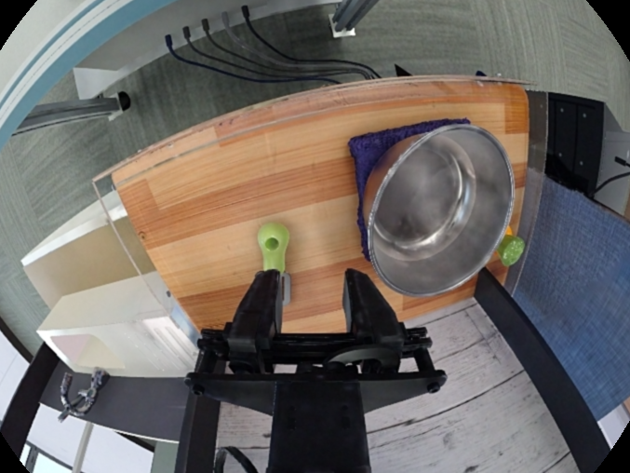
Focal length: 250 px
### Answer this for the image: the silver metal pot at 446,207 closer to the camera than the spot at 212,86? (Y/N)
Y.

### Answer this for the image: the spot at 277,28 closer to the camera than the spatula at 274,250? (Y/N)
N.

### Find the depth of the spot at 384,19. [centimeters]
Approximately 50.0 cm.

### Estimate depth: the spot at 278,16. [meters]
Approximately 0.480 m.

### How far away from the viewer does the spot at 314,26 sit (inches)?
Approximately 19.9 in.

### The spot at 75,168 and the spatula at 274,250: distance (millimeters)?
Approximately 929 mm.

